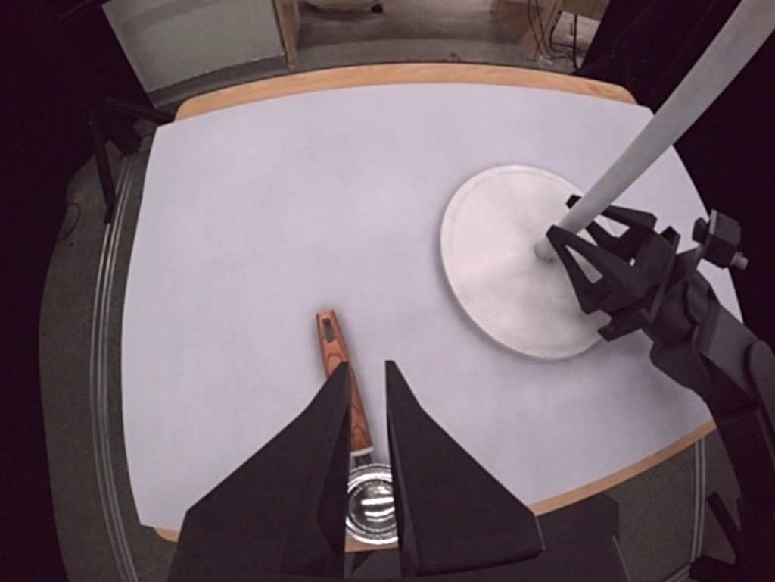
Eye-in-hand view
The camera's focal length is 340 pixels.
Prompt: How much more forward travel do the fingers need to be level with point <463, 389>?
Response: 109 mm

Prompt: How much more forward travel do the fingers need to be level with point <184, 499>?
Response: 24 mm

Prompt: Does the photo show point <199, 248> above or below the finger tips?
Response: above

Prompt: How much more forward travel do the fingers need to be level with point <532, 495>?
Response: 30 mm

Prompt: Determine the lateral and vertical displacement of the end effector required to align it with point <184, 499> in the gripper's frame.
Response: left 185 mm, then down 208 mm

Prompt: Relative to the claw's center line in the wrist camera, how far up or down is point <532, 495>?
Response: down 204 mm

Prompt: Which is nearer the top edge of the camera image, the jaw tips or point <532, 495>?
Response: the jaw tips

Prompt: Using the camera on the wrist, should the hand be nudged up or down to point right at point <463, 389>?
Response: down

